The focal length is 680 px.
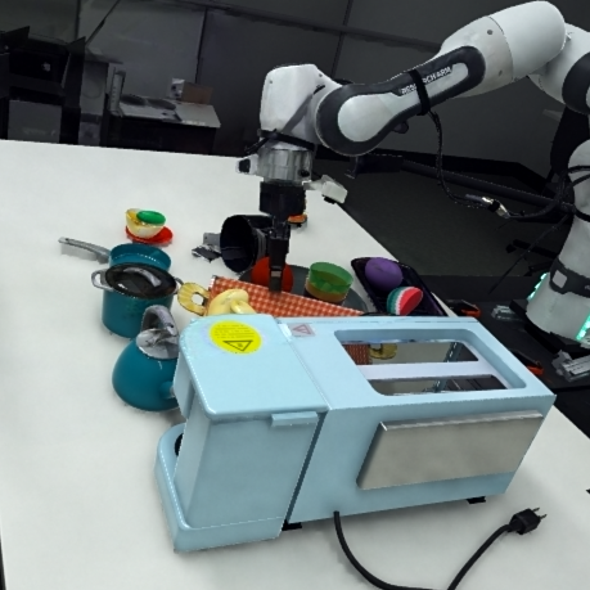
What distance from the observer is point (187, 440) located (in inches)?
29.19

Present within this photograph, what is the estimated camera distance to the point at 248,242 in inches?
55.46

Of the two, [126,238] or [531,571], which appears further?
[126,238]

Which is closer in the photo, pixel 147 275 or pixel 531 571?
pixel 531 571

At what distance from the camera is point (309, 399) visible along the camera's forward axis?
70.8 centimetres

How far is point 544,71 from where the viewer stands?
3.574 feet

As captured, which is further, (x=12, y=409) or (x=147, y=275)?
(x=147, y=275)

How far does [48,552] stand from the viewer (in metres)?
0.720

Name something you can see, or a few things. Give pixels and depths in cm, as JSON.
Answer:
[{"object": "teal pot", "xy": [124, 314], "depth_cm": 104.1}, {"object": "teal cookware", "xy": [140, 379], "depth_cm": 92.2}, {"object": "light blue toaster oven", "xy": [293, 415], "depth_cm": 69.0}, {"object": "green cup", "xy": [334, 277], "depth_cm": 121.1}]

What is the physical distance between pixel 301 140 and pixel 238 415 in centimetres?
50.7

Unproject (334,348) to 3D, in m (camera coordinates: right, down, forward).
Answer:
(0.047, 0.064, 0.815)

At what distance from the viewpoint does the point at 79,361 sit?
99.5 cm

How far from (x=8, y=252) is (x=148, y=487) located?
59.1 centimetres

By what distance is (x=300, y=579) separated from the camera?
30.37 inches

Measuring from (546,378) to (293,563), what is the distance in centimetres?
78.0

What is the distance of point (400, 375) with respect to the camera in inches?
32.88

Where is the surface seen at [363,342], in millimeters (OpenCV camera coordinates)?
(88, 61, 883)

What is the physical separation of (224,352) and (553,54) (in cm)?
71.2
